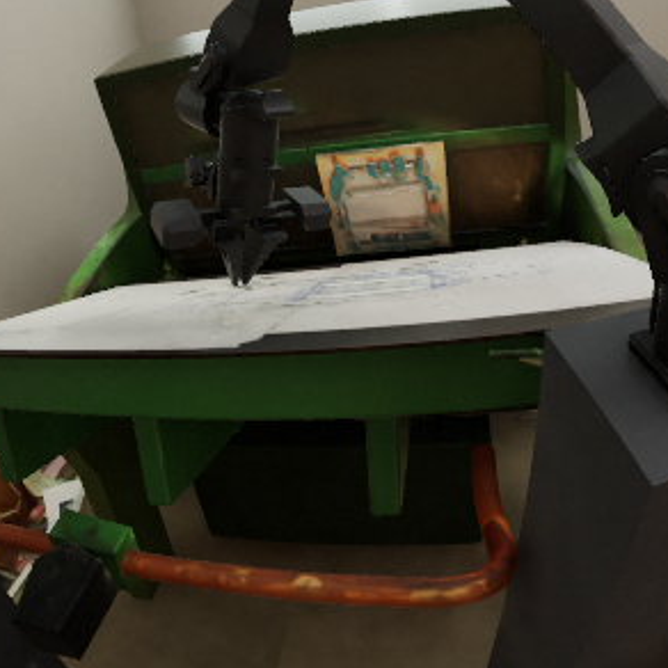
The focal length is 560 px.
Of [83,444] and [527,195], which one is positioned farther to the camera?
[527,195]

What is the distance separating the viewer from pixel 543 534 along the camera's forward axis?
1.250ft

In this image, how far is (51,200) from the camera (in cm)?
177.6

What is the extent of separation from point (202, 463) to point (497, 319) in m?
0.389

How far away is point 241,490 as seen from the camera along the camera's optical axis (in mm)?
1223

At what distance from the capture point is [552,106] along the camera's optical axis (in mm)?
944

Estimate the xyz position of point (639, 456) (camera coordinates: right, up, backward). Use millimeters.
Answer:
(145, -62, -240)

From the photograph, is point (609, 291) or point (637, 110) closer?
point (637, 110)

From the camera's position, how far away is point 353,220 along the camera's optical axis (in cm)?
113.9

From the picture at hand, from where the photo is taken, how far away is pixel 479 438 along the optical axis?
1077mm

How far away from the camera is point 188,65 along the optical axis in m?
0.939

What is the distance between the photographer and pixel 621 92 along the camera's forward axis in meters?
0.227

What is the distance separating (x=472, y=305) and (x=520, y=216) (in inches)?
26.41

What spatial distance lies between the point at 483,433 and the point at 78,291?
81.8 cm

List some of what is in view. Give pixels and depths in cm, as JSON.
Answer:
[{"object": "rectangular board", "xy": [380, 216], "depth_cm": 112.6}]

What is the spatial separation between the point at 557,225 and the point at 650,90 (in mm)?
967

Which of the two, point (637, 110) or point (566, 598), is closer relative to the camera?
point (637, 110)

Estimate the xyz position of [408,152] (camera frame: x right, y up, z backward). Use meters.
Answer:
(0.147, 0.336, -1.023)
